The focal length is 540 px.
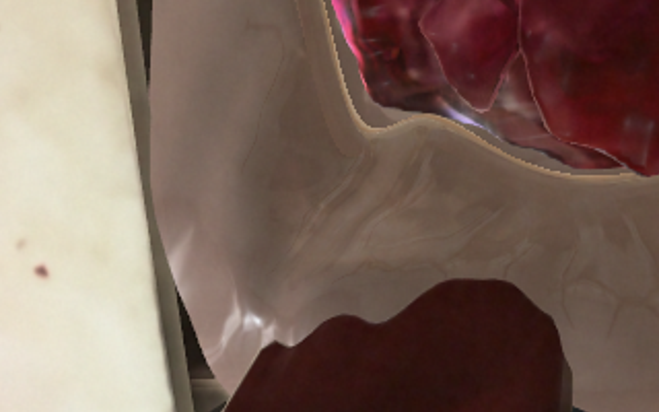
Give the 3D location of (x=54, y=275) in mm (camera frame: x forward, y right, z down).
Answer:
(192, -98, 26)

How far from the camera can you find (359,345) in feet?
0.289

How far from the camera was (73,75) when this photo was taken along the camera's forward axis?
7.43 inches

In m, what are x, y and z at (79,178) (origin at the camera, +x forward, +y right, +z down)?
(0.190, -0.086, -0.008)

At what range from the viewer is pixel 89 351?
0.628 ft

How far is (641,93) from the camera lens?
0.735 ft

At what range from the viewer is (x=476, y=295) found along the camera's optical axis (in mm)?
92

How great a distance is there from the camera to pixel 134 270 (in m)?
0.189

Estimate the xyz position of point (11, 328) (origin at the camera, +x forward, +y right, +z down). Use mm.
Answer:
(194, -117, 46)

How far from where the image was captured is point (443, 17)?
24.1 cm

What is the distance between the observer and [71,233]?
19.1 cm

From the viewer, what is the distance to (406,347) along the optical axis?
0.282 feet
